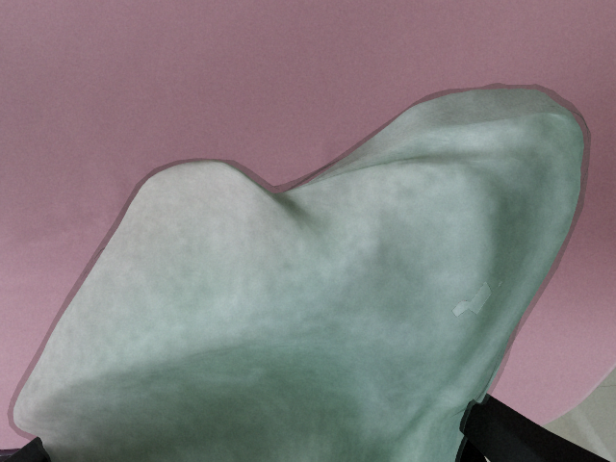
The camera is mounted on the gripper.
Along the camera's viewing axis, pixel 410,27 is 118mm out.
Pixel 20,58 appears at a camera distance of 111mm.
The estimated depth of pixel 553,33 from the camera is 124mm.
Seen from the camera, pixel 524,385 lies at a depth of 256mm.
The straight-line distance between pixel 20,58 and pixel 100,164 is 35mm.
